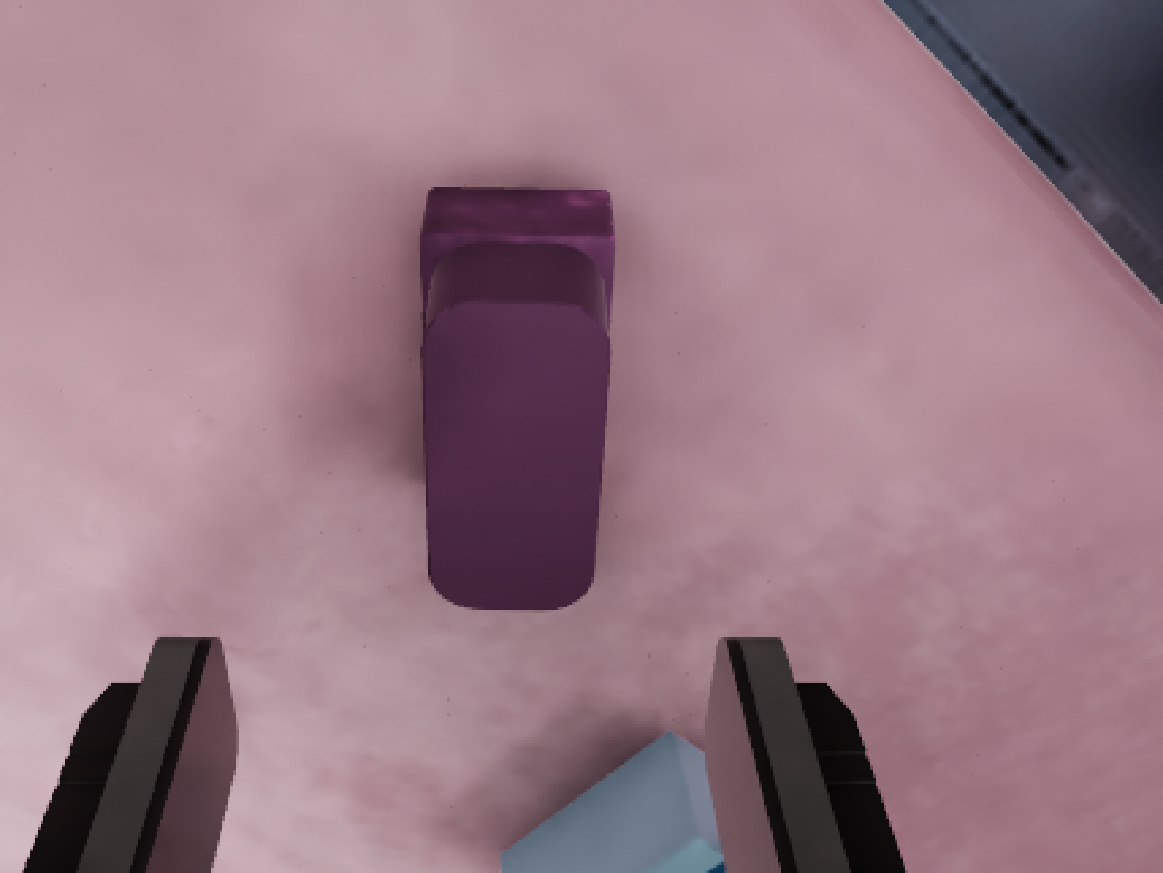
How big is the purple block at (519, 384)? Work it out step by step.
Physical span ≈ 7.1 cm
Edge pixels: (519, 187), (519, 609)
Apparent span = 609 - 187 = 422 px
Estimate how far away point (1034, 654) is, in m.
0.27
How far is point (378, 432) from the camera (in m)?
0.23
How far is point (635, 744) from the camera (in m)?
0.28
